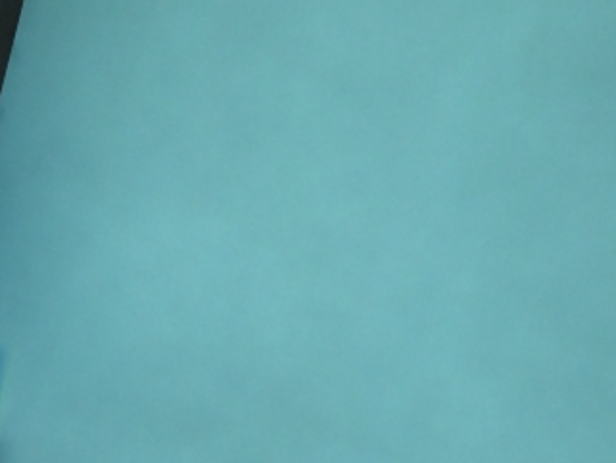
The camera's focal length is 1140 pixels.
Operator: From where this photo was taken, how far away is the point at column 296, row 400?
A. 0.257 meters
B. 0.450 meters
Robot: B. 0.450 meters
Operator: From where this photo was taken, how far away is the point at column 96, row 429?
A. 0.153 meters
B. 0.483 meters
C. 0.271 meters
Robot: B. 0.483 meters
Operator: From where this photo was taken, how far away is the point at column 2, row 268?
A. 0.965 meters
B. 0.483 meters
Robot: B. 0.483 meters
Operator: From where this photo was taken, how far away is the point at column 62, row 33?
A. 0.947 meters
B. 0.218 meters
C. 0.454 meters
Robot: C. 0.454 meters
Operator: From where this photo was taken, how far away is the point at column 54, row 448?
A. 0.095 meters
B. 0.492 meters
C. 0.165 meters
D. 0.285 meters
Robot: B. 0.492 meters
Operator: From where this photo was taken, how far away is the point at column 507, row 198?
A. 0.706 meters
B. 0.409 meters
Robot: B. 0.409 meters
